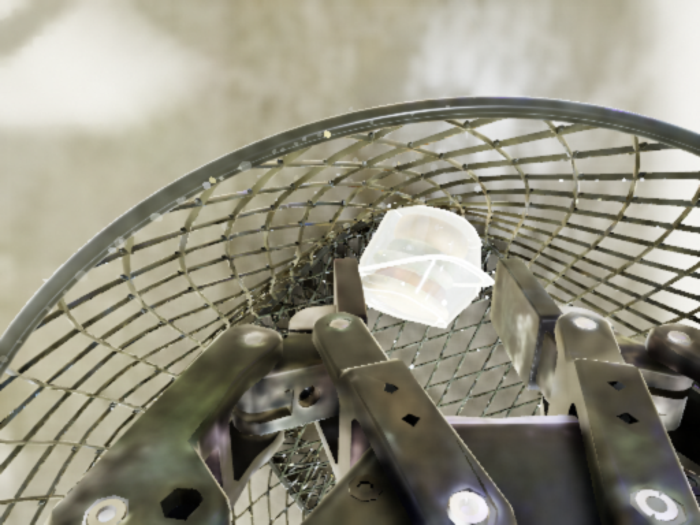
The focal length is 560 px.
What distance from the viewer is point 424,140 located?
0.296ft

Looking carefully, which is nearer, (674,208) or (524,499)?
(524,499)

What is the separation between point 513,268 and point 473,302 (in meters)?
0.034

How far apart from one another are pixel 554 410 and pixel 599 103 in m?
0.112

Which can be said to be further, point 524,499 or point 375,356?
point 375,356

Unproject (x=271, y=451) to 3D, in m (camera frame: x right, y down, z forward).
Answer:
(-0.017, 0.041, 0.122)

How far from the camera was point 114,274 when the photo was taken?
188 millimetres

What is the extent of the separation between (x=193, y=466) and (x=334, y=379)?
3.4 cm

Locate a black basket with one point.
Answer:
[487,115]

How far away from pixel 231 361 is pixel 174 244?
8.9 cm

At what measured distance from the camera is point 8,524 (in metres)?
0.204

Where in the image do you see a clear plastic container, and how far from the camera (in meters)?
[419, 242], 0.156 meters

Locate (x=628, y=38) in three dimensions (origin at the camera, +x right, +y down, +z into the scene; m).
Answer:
(0.090, -0.072, 0.181)

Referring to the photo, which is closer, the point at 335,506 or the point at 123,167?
the point at 335,506

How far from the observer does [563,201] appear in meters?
0.191

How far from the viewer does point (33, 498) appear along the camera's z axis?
104mm

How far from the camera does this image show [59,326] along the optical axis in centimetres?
19.1

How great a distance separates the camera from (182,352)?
0.195m

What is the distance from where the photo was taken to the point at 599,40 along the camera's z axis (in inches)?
7.12
